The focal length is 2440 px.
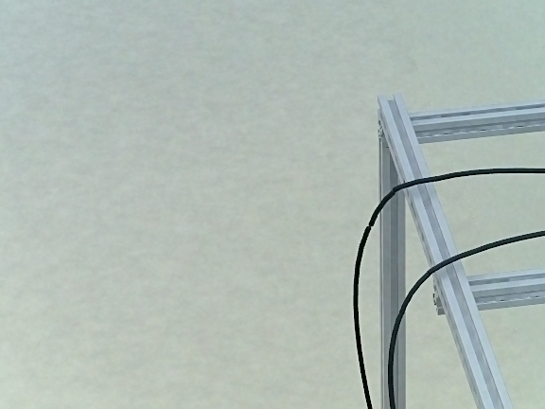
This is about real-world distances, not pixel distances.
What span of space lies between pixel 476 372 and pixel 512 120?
0.381 m

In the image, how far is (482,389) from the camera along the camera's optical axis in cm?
170.9

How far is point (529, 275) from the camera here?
1.858 meters

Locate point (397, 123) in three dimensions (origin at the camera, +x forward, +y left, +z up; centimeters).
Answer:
(201.5, -10.4, 6.7)

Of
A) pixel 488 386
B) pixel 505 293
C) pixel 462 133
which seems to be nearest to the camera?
pixel 488 386

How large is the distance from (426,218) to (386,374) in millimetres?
327

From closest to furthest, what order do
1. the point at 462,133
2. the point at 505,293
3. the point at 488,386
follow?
the point at 488,386, the point at 505,293, the point at 462,133

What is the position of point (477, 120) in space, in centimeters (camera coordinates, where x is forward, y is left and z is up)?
(204.6, -17.2, 7.0)

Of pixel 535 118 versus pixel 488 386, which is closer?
pixel 488 386

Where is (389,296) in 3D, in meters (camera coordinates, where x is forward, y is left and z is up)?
(2.135, -0.102, -0.081)

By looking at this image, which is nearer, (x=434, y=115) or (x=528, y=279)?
(x=528, y=279)

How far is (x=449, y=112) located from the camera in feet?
6.738

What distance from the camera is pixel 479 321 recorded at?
5.825ft

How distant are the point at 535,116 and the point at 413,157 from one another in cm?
13.9

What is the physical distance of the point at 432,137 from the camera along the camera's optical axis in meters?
2.049

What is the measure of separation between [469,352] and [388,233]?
36.4cm

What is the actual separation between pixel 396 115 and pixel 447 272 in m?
0.236

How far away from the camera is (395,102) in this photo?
6.667ft

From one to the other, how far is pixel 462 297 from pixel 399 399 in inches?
15.93

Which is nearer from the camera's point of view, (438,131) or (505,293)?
(505,293)

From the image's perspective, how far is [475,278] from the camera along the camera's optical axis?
1854 millimetres

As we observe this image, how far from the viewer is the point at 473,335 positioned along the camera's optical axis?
177.1cm

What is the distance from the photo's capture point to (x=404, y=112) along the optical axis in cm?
201.8
